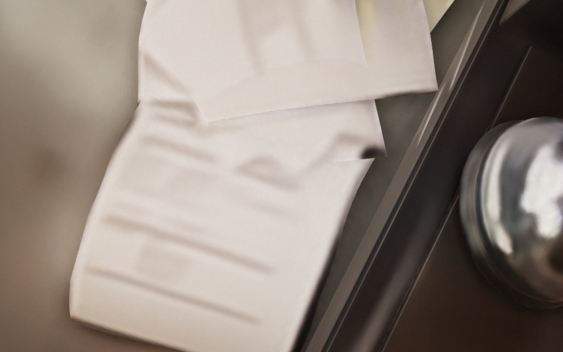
Operator: How far into the scene is pixel <149, 203>, counting from the camera?
A: 28.7 cm B: 51.6 cm
Robot: A: 28.7 cm
Operator: Estimate how far pixel <149, 203> lies from pixel <133, 283> in the physical scene.
A: 1.5 cm B: 2.8 cm
Robot: B: 2.8 cm
Operator: Give me the depth of pixel <247, 285>.
A: 28.6 cm B: 48.1 cm
Robot: A: 28.6 cm
Operator: In the actual world, pixel <131, 253> is how far from pixel <140, 124>?
A: 4.5 cm B: 2.2 cm C: 9.3 cm
Robot: A: 4.5 cm
Operator: Camera distance of pixel <133, 283>?
A: 59.3 cm B: 28.9 cm
Robot: B: 28.9 cm
Operator: Estimate how far from the lens pixel <131, 253> is.
A: 89.2 cm B: 50.5 cm C: 157.5 cm D: 28.6 cm
Robot: D: 28.6 cm
Operator: Between pixel <247, 285> and pixel <154, 203>, how far is it?
A: 4.2 cm B: 7.4 cm C: 13.1 cm
Robot: A: 4.2 cm
Operator: Distance of pixel <230, 74> from the lens?
A: 29.7 cm B: 19.2 cm C: 12.4 cm
Robot: A: 29.7 cm
